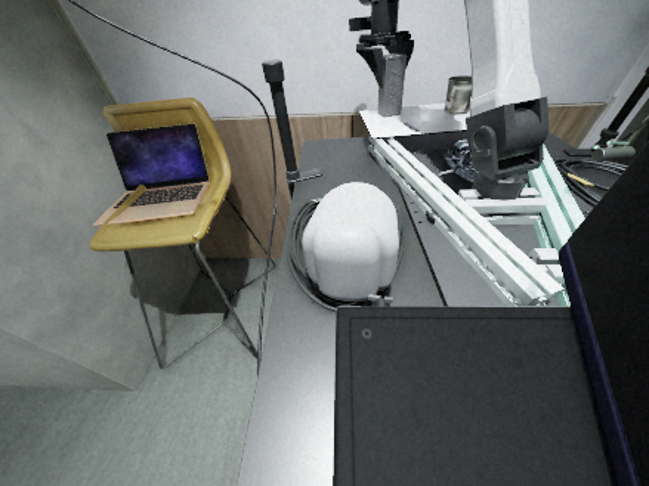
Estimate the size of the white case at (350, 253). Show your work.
True size ≈ 14.7 cm
Opposite edges: (350, 183), (350, 301)
Size in pixels = 301 − 183 = 118 px
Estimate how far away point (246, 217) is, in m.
1.38
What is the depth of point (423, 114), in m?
0.61
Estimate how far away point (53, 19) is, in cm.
79.2
